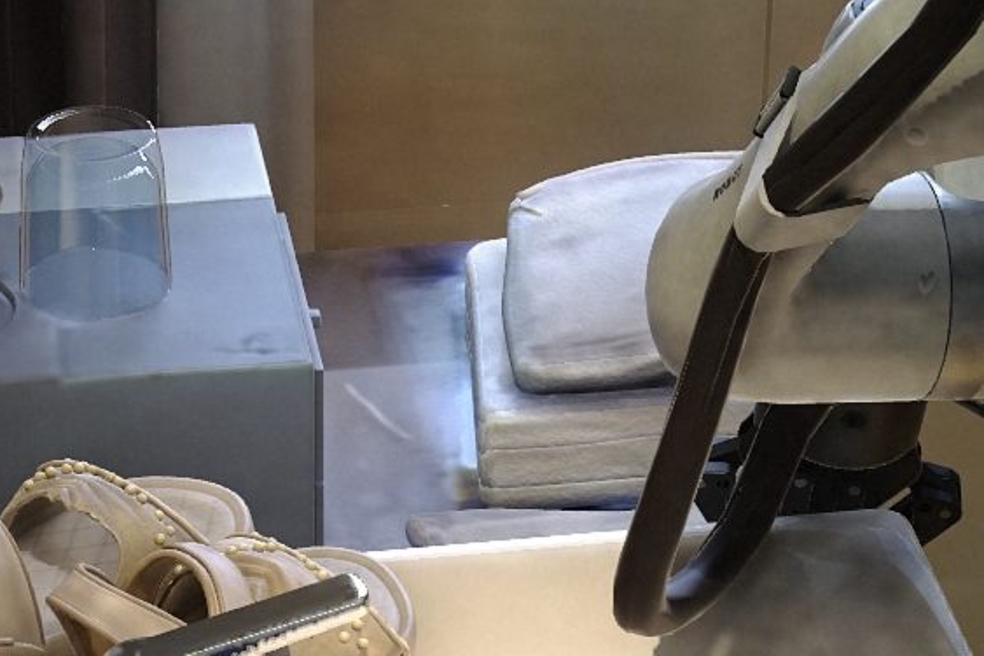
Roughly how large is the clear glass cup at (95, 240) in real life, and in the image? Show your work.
True size ≈ 10.5 cm
Edges: (95, 105), (95, 321)
Apparent size = 321 - 105 = 216 px
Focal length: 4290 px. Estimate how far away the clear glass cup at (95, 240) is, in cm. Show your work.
Depth = focal length * true size / apparent size = 4290 * 10.5 / 216 = 208.5 cm
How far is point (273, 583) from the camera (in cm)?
175.8
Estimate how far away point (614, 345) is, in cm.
214.1
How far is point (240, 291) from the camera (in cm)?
207.0
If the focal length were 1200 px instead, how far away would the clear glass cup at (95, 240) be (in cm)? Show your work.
Depth = focal length * true size / apparent size = 1200 * 10.5 / 216 = 58.3 cm
